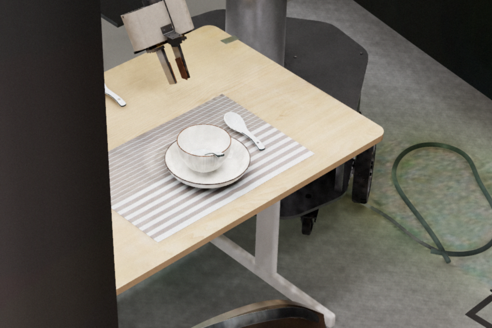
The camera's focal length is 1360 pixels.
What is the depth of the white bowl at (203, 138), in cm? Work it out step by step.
True size: about 11.1 cm
Edges: (177, 148), (230, 148)
Apparent size = 230 - 177 = 53 px
Distance = focal length * true size / apparent size = 1360 * 11.1 / 53 = 284.8 cm
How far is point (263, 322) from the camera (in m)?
2.37
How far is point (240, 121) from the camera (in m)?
3.03
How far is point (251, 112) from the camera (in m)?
3.08
